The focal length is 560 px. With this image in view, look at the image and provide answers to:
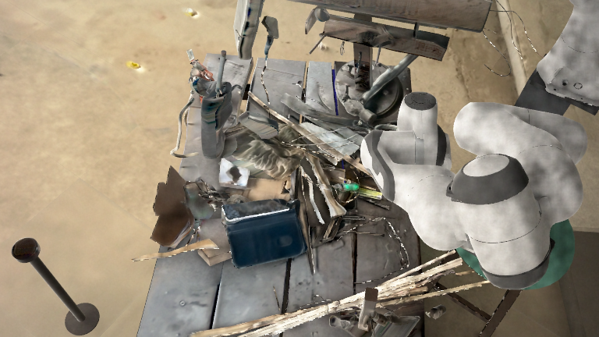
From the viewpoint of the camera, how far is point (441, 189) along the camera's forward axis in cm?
93.4

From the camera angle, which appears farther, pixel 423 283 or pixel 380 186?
pixel 423 283

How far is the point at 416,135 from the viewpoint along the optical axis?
1.206 m

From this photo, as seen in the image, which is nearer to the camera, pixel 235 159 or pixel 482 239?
pixel 482 239

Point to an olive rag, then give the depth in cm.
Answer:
(258, 150), 143.5 cm

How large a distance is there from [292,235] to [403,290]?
28.4 centimetres

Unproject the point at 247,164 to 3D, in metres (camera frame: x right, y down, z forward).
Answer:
(-0.132, -0.009, 1.428)

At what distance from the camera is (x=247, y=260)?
127.8cm

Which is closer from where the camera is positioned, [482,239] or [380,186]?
[482,239]

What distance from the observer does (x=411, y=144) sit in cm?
119.7

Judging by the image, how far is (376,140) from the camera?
3.948 feet

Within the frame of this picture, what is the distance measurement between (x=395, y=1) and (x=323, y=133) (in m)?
0.415

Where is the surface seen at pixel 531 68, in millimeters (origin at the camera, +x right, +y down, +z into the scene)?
(1118, -483, 2707)

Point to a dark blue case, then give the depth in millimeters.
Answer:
(267, 235), 1311 millimeters

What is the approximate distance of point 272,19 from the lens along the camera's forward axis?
3.872ft

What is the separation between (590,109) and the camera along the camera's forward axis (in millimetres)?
1619

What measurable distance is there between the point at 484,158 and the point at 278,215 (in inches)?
23.79

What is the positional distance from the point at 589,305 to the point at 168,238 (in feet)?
5.175

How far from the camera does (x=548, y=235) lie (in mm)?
871
